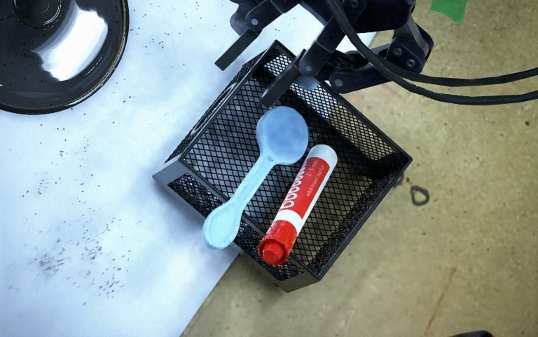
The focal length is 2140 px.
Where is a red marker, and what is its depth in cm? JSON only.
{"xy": [317, 171], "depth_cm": 129.4}
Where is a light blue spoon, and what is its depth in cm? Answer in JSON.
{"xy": [277, 132], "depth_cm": 131.5}
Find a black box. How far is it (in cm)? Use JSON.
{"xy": [311, 116], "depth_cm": 133.6}
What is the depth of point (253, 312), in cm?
131.0
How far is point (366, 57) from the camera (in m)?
1.140
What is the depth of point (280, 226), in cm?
123.7
